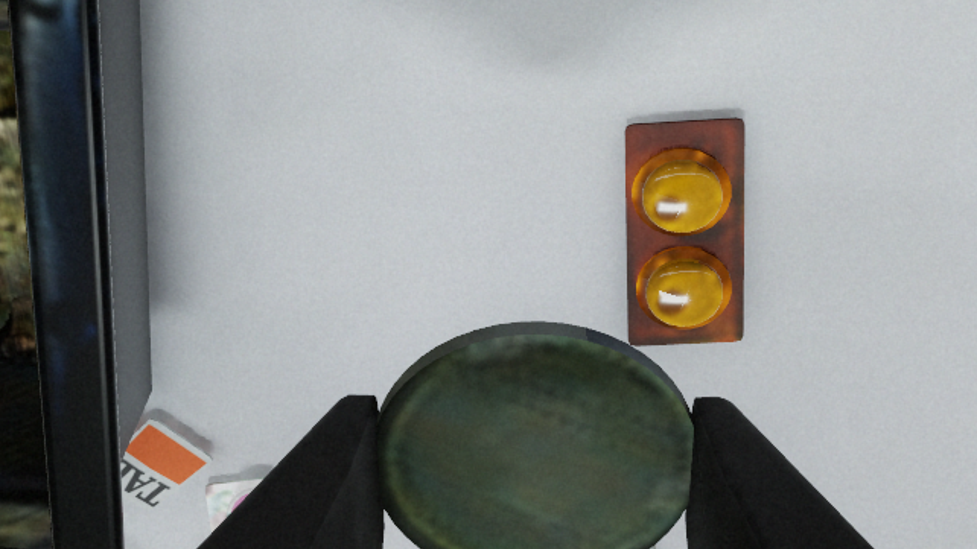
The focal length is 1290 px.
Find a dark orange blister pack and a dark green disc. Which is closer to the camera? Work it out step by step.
Dark orange blister pack: at (691, 192), depth ≈ 15.2 cm
Dark green disc: at (492, 449), depth ≈ 11.2 cm
Compare the depths: 11.2 < 15.2
Closer to the camera: dark green disc
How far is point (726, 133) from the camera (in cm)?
15.2
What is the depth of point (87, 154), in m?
0.120
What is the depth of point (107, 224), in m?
0.125
